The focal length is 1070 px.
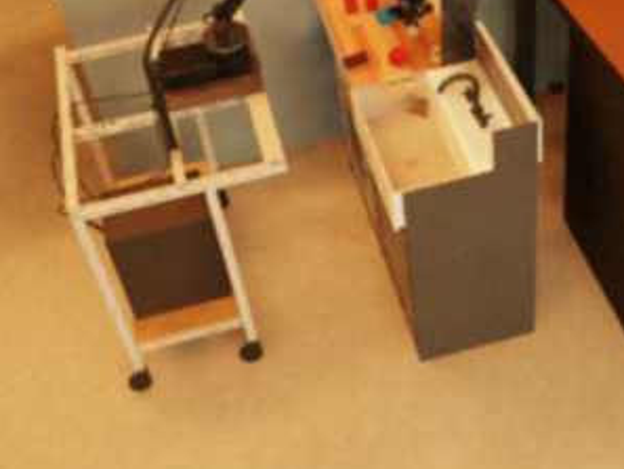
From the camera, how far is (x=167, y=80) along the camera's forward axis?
7.308 ft

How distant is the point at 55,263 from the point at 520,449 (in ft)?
4.245

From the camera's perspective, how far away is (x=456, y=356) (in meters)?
2.435

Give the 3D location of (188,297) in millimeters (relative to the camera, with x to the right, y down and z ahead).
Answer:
(-273, 139, 2389)

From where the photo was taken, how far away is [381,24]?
95.52 inches

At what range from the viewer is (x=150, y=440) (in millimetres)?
2397

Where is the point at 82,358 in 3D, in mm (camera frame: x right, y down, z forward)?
(-543, 294, 2584)

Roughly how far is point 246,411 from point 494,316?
0.593 m

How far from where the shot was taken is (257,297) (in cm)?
263.9

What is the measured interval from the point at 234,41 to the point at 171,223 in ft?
1.309

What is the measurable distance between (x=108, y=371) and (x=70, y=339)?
0.493 ft

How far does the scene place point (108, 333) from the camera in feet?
8.618

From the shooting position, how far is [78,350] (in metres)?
2.604

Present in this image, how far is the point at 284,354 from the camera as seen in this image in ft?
8.228

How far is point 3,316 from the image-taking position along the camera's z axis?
2.712m

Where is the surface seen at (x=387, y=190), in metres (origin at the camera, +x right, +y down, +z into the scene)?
(0.148, -0.086, 2.080)
